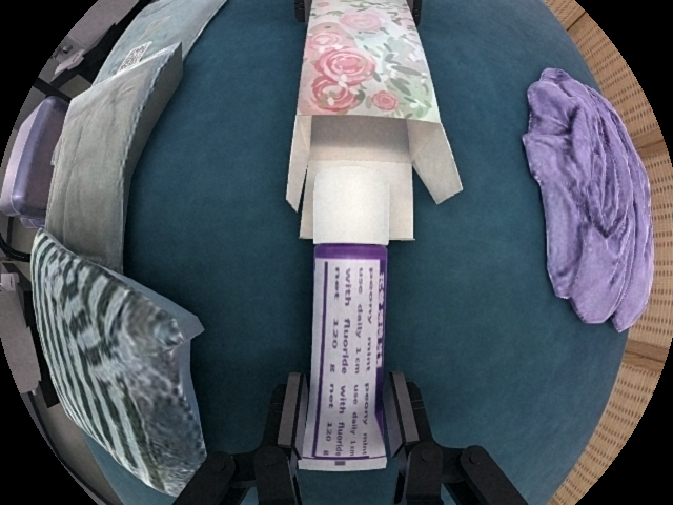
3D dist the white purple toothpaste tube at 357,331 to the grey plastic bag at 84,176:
22 cm
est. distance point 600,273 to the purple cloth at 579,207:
5 cm
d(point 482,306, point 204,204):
17 cm
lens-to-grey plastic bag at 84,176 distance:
10 cm
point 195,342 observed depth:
12 cm
